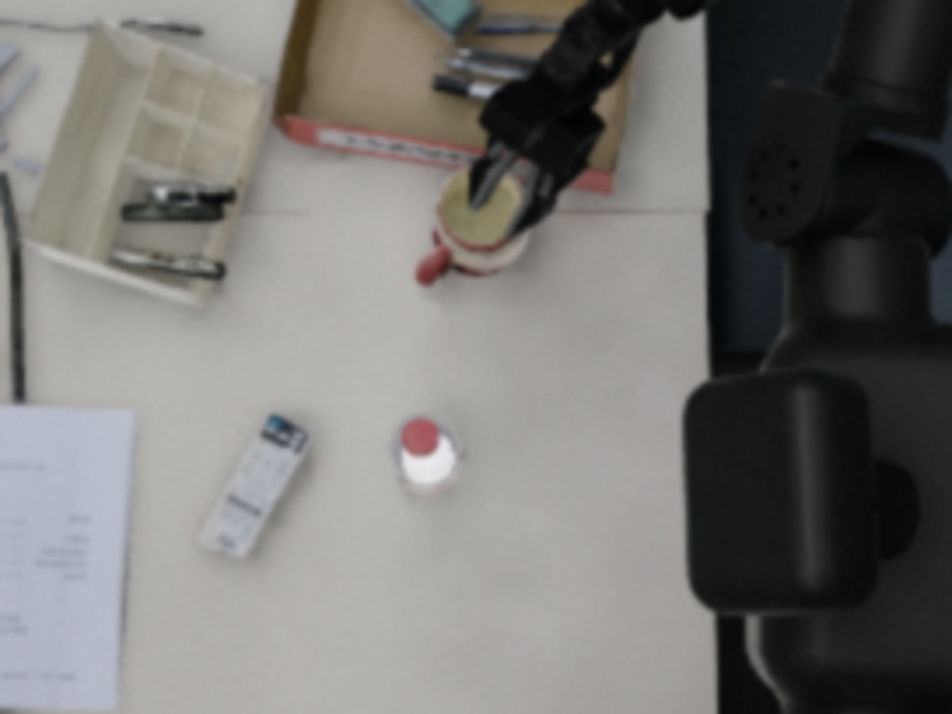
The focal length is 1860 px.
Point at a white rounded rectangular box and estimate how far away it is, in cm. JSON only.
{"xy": [229, 526], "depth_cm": 175.7}
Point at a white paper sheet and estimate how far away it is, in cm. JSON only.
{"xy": [22, 607], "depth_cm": 175.6}
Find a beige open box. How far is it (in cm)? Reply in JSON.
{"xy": [89, 176], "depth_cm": 184.5}
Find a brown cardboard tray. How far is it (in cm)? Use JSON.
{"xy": [348, 57], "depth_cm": 186.4}
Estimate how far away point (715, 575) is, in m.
1.143
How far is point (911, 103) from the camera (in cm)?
126.0
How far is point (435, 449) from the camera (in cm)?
157.6
